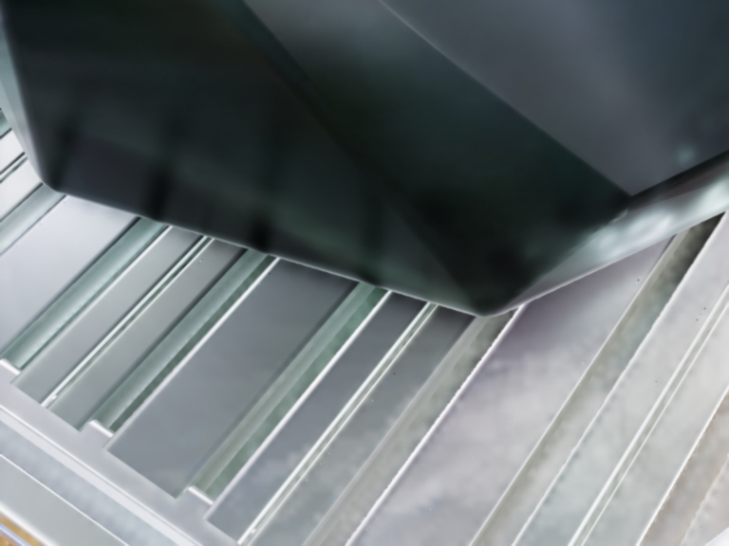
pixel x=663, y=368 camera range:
266 mm.
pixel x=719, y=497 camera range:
247 mm.
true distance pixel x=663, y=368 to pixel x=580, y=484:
38 mm.
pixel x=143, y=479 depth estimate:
251 mm.
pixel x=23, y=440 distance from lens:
268 mm.
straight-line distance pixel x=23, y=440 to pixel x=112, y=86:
88 mm.
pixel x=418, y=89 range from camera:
231 mm.
